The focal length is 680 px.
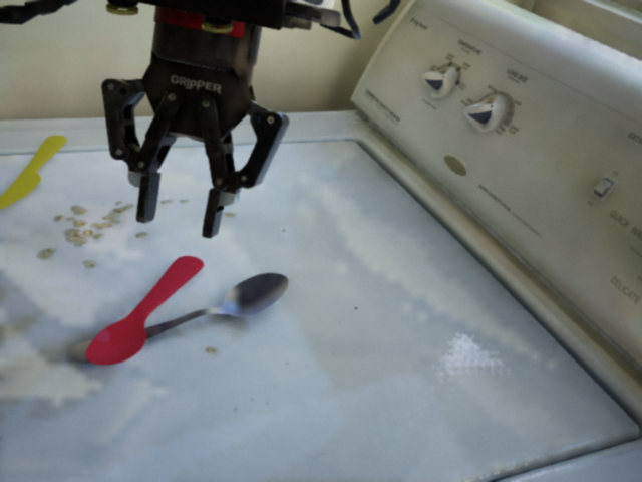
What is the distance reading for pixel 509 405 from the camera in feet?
1.589

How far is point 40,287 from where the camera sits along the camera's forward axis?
0.527 metres

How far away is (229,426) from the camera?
0.432 metres

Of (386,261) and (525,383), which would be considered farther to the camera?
(386,261)

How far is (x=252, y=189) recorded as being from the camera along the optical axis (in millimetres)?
703

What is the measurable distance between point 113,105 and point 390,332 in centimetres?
27.1

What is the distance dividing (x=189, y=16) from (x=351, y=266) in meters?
0.255

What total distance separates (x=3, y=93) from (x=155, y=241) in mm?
375

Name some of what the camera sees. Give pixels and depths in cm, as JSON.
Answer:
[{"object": "silver metal spoon", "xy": [250, 301], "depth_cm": 52.9}, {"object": "yellow plastic knife", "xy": [14, 192], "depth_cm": 63.9}, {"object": "small washer knob", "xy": [435, 87], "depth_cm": 77.6}, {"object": "red plastic spoon", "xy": [121, 337], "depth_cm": 47.4}]

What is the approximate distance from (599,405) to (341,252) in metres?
0.248

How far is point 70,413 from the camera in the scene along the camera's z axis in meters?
0.426

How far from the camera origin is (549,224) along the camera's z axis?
1.997 ft

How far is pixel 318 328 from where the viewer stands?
1.712ft

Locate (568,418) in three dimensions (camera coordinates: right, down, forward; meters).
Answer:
(0.176, 0.126, 0.483)

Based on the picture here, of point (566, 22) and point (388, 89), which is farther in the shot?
point (566, 22)

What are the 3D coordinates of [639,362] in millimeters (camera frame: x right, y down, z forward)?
(241, 91, 512)

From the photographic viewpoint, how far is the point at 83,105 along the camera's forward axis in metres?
0.865

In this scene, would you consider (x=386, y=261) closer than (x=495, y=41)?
Yes
